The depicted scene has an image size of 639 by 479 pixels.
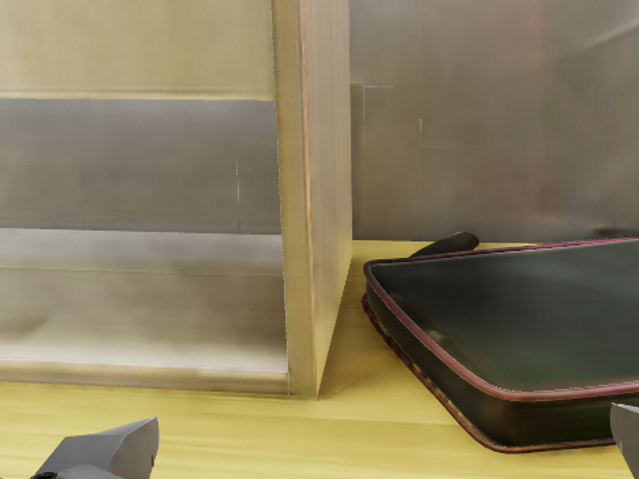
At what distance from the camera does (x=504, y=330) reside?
0.475 m

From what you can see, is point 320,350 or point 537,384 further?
point 320,350

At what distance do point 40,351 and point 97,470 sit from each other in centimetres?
36.1

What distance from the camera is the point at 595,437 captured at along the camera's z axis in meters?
0.426

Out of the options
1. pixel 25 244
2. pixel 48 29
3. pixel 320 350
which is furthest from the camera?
pixel 25 244

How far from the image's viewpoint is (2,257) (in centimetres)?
60.2

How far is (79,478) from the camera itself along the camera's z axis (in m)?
0.143

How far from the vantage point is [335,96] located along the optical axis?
0.509 m

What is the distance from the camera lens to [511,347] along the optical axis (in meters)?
0.458

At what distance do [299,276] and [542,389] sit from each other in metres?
0.119

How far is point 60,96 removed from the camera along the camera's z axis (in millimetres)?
425

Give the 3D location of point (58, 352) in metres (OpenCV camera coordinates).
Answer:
(-0.133, 0.058, 0.488)

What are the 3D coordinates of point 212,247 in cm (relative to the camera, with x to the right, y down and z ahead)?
(-6.8, 0.5, 60.7)

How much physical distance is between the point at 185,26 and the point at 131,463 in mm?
253

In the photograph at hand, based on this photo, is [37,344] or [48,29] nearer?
[48,29]

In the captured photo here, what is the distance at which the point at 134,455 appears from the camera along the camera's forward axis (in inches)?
7.66

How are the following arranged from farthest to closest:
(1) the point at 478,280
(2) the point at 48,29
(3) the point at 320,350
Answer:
(1) the point at 478,280, (3) the point at 320,350, (2) the point at 48,29

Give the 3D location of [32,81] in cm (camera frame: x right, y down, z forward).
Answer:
(-12.6, -7.0, 42.4)

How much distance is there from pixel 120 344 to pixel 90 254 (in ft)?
0.407

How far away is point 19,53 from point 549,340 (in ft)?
0.912

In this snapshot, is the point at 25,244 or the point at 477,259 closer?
the point at 477,259

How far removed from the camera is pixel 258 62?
0.407 metres

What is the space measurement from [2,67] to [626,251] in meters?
0.367
